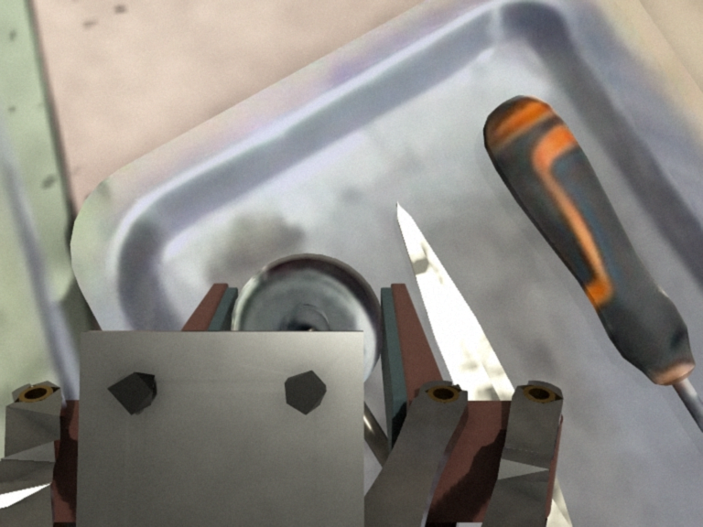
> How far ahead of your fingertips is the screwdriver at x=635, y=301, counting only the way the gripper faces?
Approx. 1.5 centimeters.
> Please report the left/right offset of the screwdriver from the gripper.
Around 10.4 centimeters to the right.
